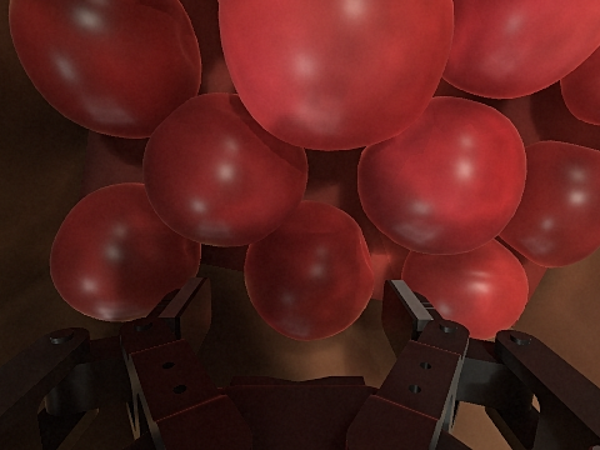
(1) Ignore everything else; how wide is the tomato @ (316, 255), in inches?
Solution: 2.3 in
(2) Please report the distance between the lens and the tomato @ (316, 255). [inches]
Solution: 5.7 in
